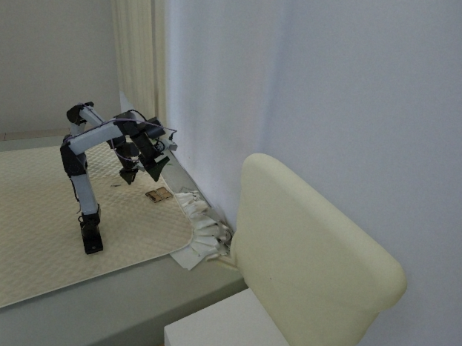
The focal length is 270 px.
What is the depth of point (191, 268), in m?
1.186
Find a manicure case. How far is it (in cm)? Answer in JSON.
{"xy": [165, 194], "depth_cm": 155.9}
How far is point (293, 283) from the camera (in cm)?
87.1
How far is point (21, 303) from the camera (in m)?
0.969
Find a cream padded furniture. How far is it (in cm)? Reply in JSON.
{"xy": [304, 241], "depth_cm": 80.1}
